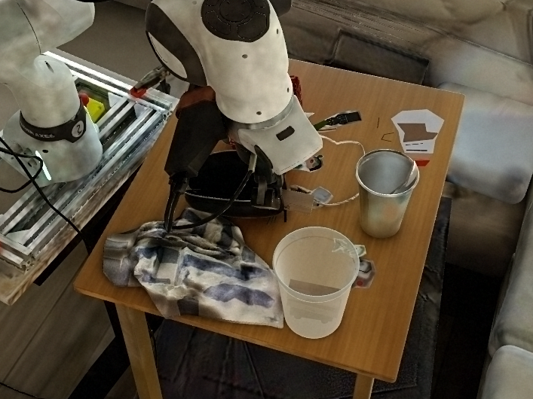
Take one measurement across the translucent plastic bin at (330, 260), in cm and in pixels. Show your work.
True size ~ 16.1 cm
Edge pixels: (292, 330), (328, 228)
Size in the image = sqrt((328 - 292)**2 + (330 - 228)**2) = 108 px
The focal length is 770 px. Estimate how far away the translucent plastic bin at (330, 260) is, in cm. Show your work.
Distance = focal length * true size / size in the image = 770 * 16.1 / 108 = 114.8 cm
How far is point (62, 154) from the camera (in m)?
1.490
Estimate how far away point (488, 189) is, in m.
1.956
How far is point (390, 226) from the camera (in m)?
1.189
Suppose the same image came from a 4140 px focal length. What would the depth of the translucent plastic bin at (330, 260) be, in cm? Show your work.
Distance = focal length * true size / size in the image = 4140 * 16.1 / 108 = 617.2 cm
